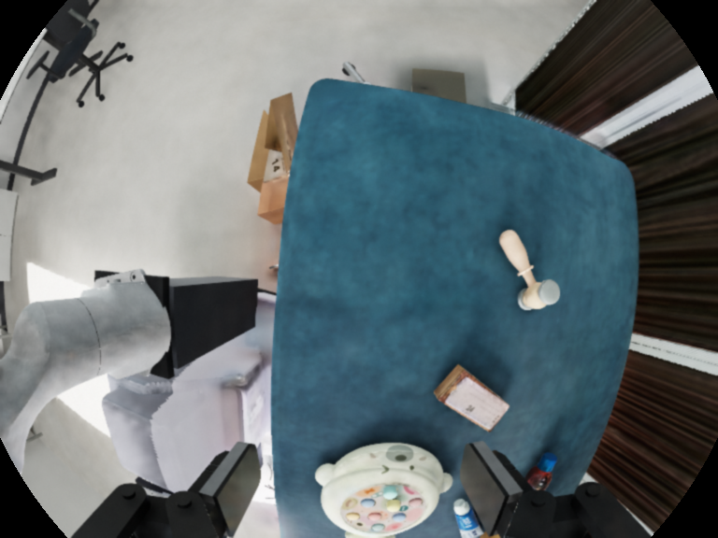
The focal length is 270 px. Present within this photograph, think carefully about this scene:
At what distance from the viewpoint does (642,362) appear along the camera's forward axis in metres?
0.397

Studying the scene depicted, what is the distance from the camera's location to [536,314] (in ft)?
1.198

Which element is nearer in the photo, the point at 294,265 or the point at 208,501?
the point at 208,501

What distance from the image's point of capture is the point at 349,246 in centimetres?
36.6

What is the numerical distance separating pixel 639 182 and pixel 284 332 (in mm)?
805

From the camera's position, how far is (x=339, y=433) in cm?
36.5

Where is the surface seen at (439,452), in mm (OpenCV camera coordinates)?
(132, 301, 365)

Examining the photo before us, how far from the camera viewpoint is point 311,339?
14.38 inches

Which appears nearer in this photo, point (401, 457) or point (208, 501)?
point (208, 501)

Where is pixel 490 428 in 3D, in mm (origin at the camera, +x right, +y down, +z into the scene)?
(202, 245, 337)

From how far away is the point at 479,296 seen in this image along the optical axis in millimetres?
365

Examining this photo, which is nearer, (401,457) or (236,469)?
(236,469)

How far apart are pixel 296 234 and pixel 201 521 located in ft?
1.138

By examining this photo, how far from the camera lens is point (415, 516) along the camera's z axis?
31.4 cm

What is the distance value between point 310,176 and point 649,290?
0.779 m

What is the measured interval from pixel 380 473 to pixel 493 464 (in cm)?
34.2

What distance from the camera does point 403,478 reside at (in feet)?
1.045

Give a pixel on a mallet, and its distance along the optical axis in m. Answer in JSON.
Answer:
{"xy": [509, 238], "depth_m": 0.336}
